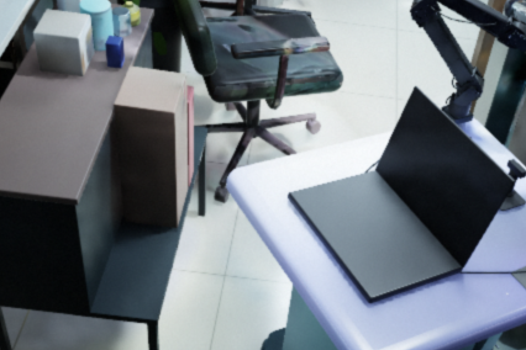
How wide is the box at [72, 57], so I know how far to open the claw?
0.17m.

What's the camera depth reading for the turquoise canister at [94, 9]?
2.28m.

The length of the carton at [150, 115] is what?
0.46m.

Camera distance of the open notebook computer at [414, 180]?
2.04m.

